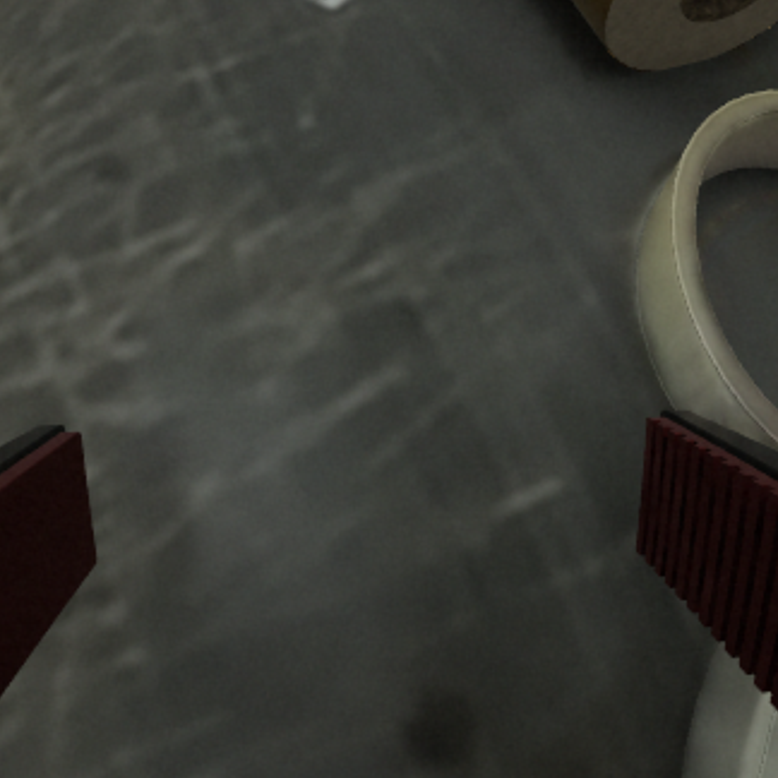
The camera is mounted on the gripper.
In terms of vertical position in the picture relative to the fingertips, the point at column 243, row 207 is further up.
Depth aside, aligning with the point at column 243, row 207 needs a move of 26 millimetres to the left and 45 millimetres up.
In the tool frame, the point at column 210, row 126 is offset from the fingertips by 35 millimetres to the left, 67 millimetres up and 69 millimetres forward.
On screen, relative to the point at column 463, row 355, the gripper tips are lower.
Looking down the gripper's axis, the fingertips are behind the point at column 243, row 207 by 59 millimetres.
